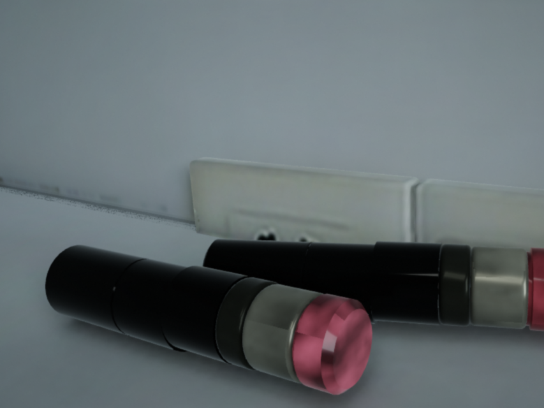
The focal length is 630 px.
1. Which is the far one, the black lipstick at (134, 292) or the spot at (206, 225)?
spot at (206, 225)
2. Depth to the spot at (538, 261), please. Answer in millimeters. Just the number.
131
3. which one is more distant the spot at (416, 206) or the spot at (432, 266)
spot at (416, 206)
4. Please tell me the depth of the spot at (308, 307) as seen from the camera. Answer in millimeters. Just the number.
116
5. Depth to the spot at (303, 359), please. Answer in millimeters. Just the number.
113
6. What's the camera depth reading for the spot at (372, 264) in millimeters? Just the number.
140
